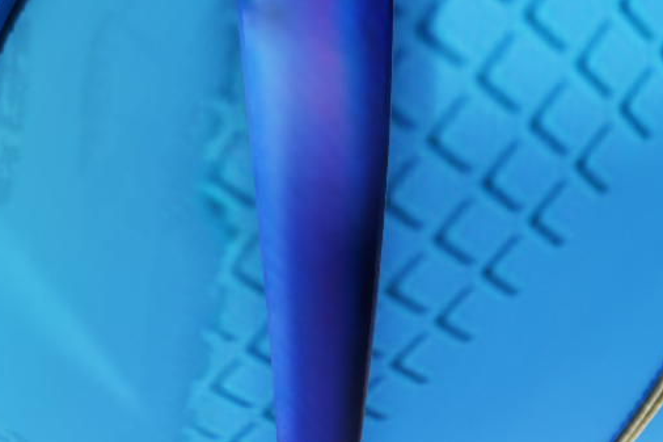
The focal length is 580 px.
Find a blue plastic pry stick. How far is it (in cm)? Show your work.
Pixel: (315, 80)
Endpoints: (248, 135), (390, 125)
Span in pixels = √((390 − 248)² + (135 − 125)²) = 142 px
Real span ≈ 1.1 cm
Distance = focal length × real span / span in pixels = 580 × 1.1 / 142 = 4.5 cm
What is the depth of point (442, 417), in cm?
6.8
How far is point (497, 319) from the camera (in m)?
0.062
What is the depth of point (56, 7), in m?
0.052
